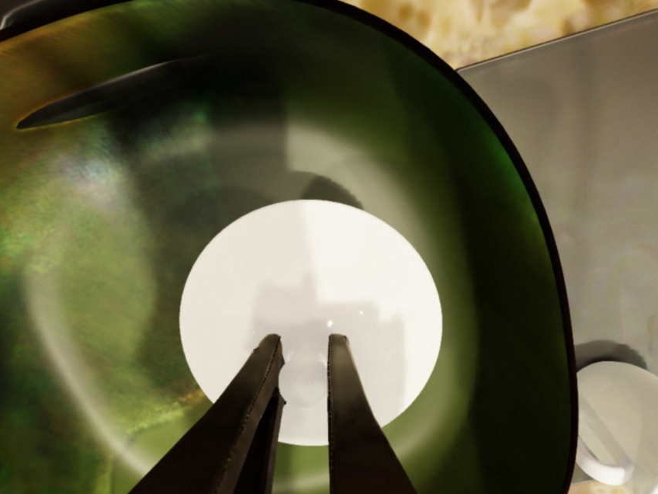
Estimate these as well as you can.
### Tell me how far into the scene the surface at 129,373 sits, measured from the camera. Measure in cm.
24.1

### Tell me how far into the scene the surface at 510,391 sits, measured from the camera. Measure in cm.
18.0

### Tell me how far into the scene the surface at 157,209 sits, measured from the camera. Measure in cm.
21.1

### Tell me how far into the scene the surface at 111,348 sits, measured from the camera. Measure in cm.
23.7

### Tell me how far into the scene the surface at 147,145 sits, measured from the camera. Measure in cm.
19.9

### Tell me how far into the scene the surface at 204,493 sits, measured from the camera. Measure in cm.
4.9

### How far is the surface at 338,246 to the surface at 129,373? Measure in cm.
21.8

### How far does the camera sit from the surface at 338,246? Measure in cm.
10.9

